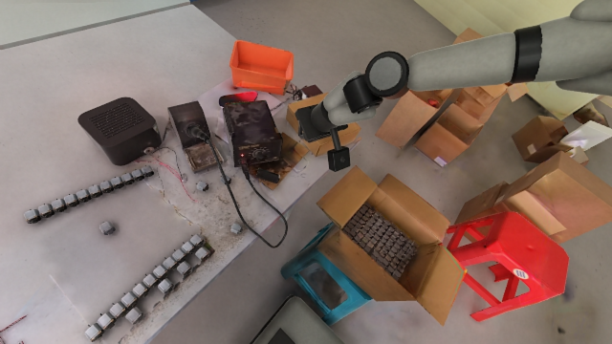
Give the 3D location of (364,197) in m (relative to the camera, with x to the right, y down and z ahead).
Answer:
(0.193, 0.083, 0.848)

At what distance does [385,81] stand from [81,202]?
1.981 ft

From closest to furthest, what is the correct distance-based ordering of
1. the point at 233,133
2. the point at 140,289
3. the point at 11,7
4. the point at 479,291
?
the point at 140,289 < the point at 233,133 < the point at 11,7 < the point at 479,291

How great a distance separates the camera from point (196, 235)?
0.515 m

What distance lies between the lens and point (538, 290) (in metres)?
1.073

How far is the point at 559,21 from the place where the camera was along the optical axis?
0.284 metres

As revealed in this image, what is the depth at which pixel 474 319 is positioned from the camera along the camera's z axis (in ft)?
4.519

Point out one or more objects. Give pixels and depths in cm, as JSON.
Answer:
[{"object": "red stool", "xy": [527, 247], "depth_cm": 111.9}, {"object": "orange tub", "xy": [265, 68], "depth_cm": 85.5}, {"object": "black soldering station", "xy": [253, 127], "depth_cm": 60.2}]

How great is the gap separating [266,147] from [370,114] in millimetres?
264

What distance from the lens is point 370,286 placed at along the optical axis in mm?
824

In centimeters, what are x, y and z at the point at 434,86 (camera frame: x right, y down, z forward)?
(18.0, -12.0, 36.0)

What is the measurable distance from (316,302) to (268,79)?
93.8 centimetres

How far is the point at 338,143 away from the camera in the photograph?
506mm

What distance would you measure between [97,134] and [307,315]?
928mm

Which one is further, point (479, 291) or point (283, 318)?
point (479, 291)

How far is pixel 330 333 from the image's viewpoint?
1.016 m

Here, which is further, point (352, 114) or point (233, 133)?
point (233, 133)

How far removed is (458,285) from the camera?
30.50 inches
